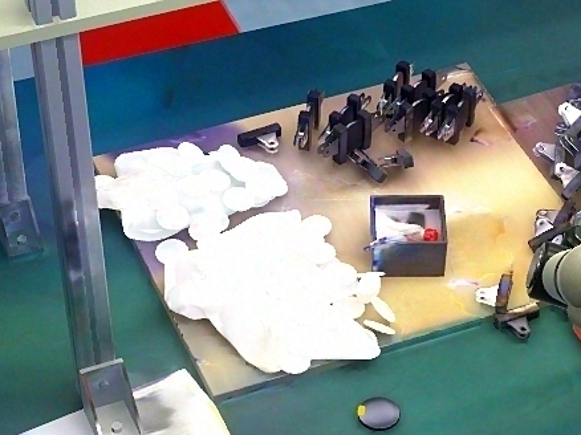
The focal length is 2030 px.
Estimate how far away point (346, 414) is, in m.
2.454
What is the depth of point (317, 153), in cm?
277.0
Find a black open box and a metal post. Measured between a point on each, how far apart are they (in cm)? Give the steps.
Black open box: pixel (391, 251), depth ≈ 257.0 cm
Metal post: pixel (74, 230), depth ≈ 223.6 cm
Offset across the image ≈ 34.2 cm
Depth offset = 257.0 − 223.6 = 33.4 cm
Total distance = √(offset across the image² + depth offset²) = √(34.2² + 33.4²) = 47.8 cm
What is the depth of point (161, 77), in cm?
289.0
